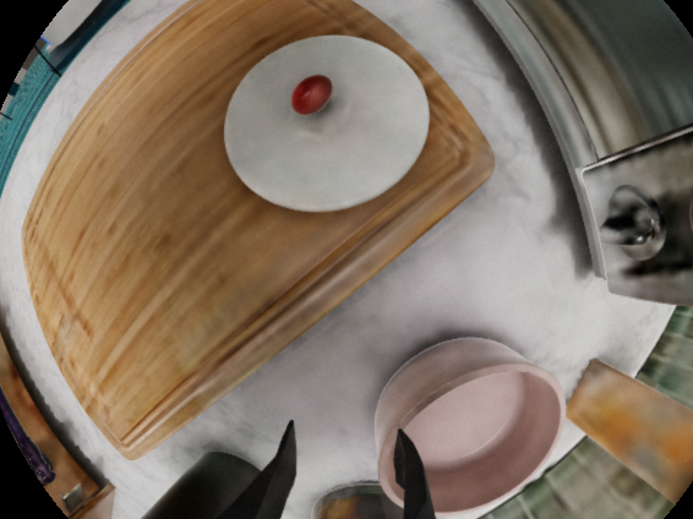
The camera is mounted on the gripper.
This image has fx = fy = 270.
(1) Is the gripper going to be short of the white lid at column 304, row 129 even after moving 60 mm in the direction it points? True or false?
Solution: False
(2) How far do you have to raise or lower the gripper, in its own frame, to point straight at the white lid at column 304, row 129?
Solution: Up 134 mm
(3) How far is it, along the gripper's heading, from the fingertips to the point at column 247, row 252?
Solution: 56 mm
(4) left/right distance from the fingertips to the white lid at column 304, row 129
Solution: Left 25 mm
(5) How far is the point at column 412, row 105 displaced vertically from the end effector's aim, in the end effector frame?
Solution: Up 148 mm
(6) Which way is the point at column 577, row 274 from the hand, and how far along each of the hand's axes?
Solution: Right 165 mm, up 56 mm, forward 81 mm
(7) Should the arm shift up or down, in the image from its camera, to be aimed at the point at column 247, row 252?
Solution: Up
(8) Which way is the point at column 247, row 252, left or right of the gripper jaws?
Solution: Left
